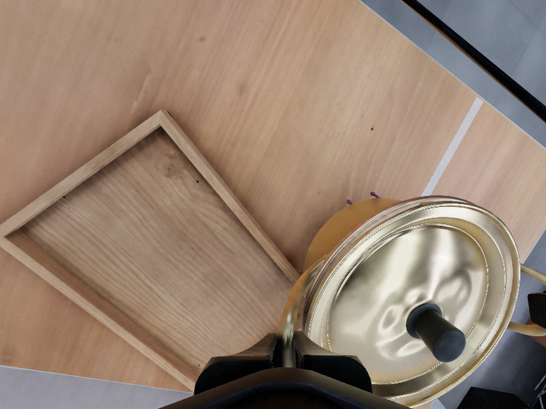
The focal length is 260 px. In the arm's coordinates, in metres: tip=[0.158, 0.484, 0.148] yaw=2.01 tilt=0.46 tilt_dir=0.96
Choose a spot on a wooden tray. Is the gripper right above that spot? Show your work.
Wooden tray: at (166, 224)
Going straight down, the gripper lands at: (257, 256)
Error right in the picture ≈ -0.082 m
Error up in the picture ≈ 0.043 m
Picture right, in the arm's axes = (cos(yaw), sin(yaw)) = (cos(2.01), sin(2.01)) = (-0.425, 0.905)
Picture up, in the arm's axes = (-sin(yaw), cos(yaw)) = (-0.905, -0.425)
Move = error right · picture right + error up · picture up = -0.082 · (-0.425, 0.905) + 0.043 · (-0.905, -0.425) = (-0.004, -0.092) m
Goal = tip + move = (0.158, 0.484) + (-0.004, -0.092) = (0.154, 0.392) m
Distance to move = √((-0.004)² + (-0.092)²) = 0.092 m
Lined up (within 0.02 m)? 0.092 ≥ 0.02, so no
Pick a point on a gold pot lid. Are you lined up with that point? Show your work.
Gold pot lid: at (429, 309)
Going straight down, the gripper lands at: (257, 256)
Error right in the picture ≈ 0.099 m
Error up in the picture ≈ 0.011 m (measured parallel to the ground, though from here the point appears below the landing spot)
Picture right, in the arm's axes = (cos(yaw), sin(yaw)) = (cos(2.01), sin(2.01)) = (-0.425, 0.905)
Picture up, in the arm's axes = (-sin(yaw), cos(yaw)) = (-0.905, -0.425)
Move = error right · picture right + error up · picture up = 0.099 · (-0.425, 0.905) + 0.011 · (-0.905, -0.425) = (-0.052, 0.085) m
Goal = tip + move = (0.158, 0.484) + (-0.052, 0.085) = (0.106, 0.569) m
Distance to move = √((-0.052)² + 0.085²) = 0.100 m
Lined up (within 0.02 m)? 0.100 ≥ 0.02, so no
